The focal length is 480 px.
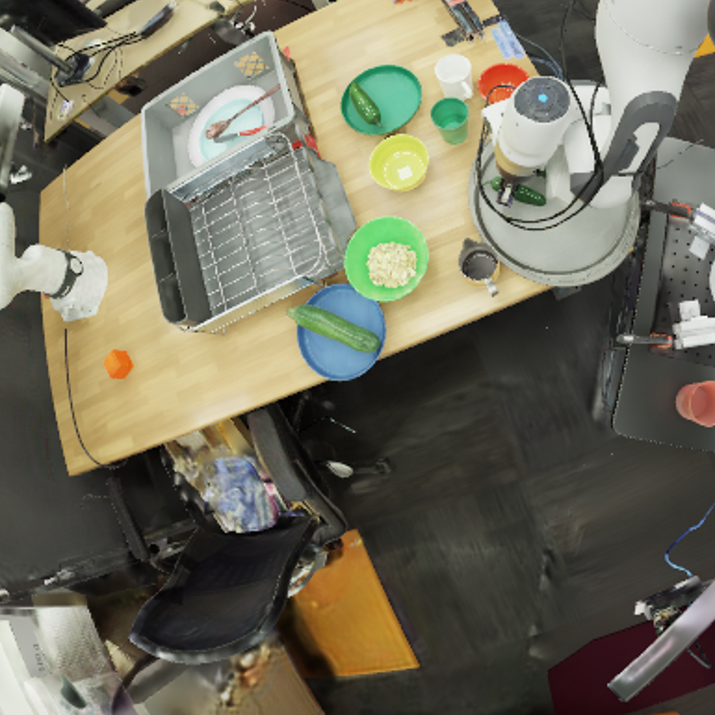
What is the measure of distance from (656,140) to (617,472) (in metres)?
1.320

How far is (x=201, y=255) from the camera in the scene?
3.355 feet

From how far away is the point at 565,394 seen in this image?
148.8 centimetres

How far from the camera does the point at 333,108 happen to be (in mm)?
977

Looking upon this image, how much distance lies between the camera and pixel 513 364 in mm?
1549

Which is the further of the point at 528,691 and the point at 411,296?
the point at 528,691

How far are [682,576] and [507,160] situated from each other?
5.237 feet

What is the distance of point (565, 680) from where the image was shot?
142.5cm

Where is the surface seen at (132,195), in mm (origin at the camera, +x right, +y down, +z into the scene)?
(-633, -411, 1166)

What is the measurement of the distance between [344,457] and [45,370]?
1069 millimetres

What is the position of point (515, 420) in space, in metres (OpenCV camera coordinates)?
(0.524, 0.222, 1.541)

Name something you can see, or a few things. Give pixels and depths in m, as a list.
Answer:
- drying rack (201, 182): 0.971 m
- grey storage bin (164, 121): 1.088 m
- green bowl (407, 234): 0.875 m
- green plate (403, 84): 0.921 m
- yellow bowl (387, 166): 0.925 m

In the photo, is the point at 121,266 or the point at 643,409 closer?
the point at 643,409

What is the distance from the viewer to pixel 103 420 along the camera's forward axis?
1.161 metres

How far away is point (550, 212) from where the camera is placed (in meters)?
0.814

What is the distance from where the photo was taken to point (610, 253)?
0.771 m

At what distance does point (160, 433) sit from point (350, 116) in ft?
2.800

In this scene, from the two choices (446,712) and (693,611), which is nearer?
(693,611)
